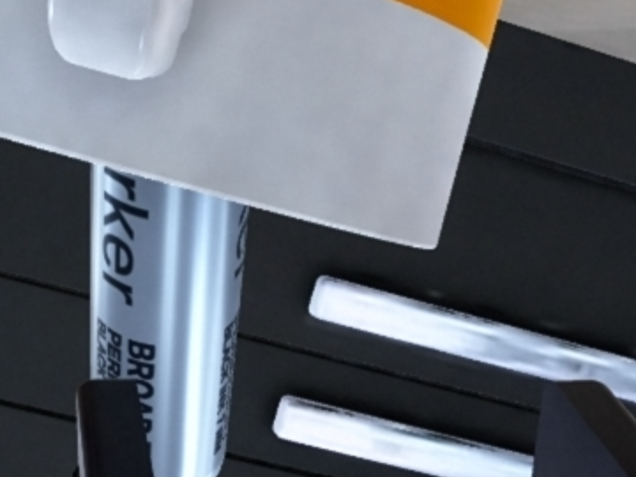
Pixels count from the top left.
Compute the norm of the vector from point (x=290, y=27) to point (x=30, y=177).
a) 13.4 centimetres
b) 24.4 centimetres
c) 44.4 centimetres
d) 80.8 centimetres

c)

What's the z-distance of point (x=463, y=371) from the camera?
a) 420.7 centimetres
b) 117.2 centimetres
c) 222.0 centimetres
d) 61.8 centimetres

d)

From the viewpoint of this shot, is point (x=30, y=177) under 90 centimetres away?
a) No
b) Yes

b)

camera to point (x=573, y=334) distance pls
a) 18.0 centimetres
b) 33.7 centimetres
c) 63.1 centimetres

c)

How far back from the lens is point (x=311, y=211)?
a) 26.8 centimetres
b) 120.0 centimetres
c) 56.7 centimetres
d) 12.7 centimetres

d)

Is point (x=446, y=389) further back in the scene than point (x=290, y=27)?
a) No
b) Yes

b)

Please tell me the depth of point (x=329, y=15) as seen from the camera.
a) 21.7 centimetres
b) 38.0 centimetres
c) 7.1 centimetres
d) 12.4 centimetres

d)

